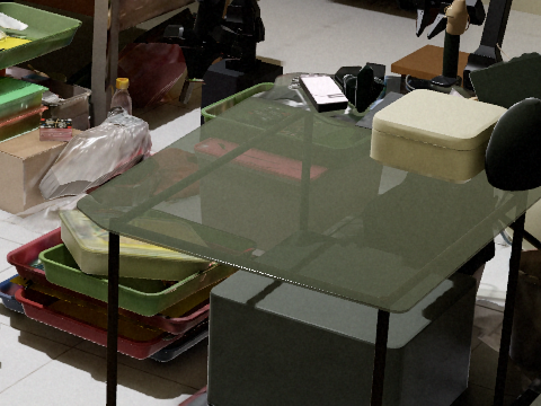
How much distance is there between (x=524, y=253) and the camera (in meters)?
3.082

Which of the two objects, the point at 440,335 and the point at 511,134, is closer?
the point at 511,134

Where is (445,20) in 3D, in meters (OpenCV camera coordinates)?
(0.349, -0.362, 3.325)

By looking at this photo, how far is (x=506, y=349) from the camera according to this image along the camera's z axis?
2.754m

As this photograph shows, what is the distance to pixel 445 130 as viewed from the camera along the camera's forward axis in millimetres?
2626

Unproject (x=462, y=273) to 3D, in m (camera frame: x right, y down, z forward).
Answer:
(0.334, 0.123, 2.907)

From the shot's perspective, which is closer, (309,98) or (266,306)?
(266,306)

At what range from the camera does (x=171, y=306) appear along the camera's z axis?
3.015 m

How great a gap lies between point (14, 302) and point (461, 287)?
0.855m

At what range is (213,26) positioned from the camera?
3613 mm

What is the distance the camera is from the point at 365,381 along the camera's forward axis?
267.9cm

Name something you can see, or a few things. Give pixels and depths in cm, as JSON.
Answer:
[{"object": "cream case", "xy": [419, 137], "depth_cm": 263.7}]

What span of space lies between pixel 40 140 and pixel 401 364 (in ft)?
4.090

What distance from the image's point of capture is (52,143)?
141.59 inches

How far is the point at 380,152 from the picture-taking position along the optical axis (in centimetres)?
268.4

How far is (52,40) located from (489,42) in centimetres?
96.5

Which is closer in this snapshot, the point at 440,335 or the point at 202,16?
the point at 440,335

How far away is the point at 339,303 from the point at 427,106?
357 mm
